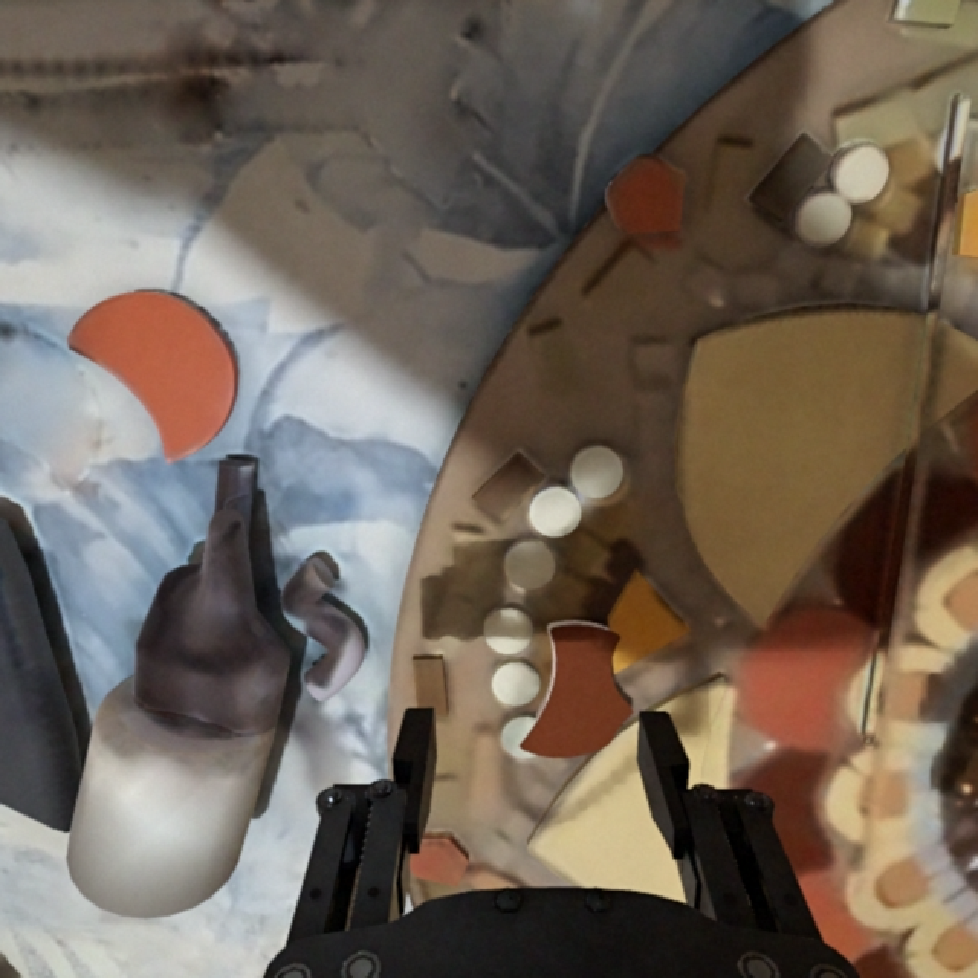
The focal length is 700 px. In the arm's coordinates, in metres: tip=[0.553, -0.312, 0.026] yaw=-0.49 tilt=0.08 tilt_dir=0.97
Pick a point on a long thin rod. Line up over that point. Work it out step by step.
Long thin rod: pixel (942, 246)
Where the gripper would land: (527, 646)
Error right in the image ≈ 0.106 m
Error up in the image ≈ 0.122 m
Image right, in the arm's axes = (cos(yaw), sin(yaw)) = (cos(-0.49), sin(-0.49)) = (0.882, -0.471)
Image up, in the arm's axes = (-sin(yaw), cos(yaw)) = (0.471, 0.882)
Move = error right * image right + error up * image up = 0.106 * (0.882, -0.471) + 0.122 * (0.471, 0.882) = (0.151, 0.058) m
New position = tip + move = (0.553, -0.312) + (0.151, 0.058) = (0.704, -0.254) m
Length of the move = sqrt(0.151^2 + 0.058^2) = 0.162 m
Already lined up (within 0.02 m)? 0.162 >= 0.02, so no
